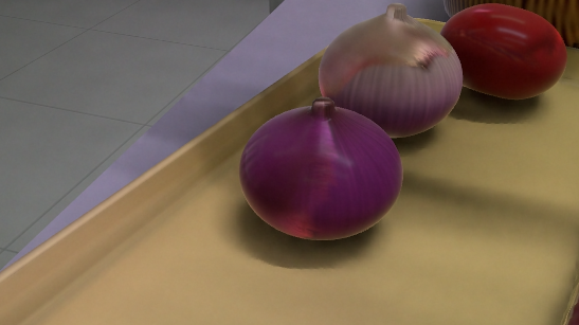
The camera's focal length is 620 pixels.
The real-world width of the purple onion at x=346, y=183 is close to 61 mm.
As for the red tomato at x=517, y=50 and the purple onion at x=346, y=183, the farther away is the red tomato.
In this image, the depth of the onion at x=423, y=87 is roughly 299 mm.
